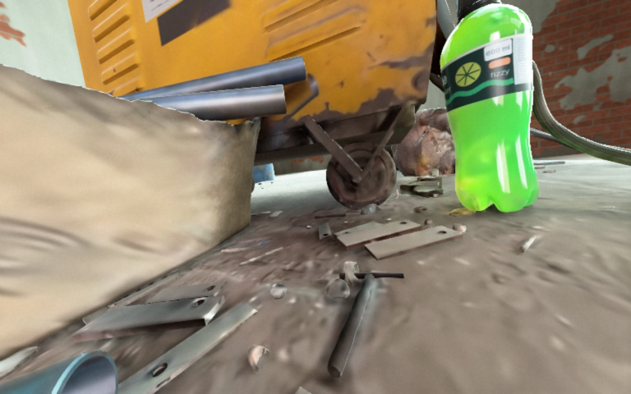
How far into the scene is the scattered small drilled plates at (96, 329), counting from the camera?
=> about 11 centimetres
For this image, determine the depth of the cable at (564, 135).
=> about 20 centimetres
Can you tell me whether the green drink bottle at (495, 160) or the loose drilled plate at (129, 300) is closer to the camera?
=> the loose drilled plate
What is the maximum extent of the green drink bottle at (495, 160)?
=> about 17 centimetres
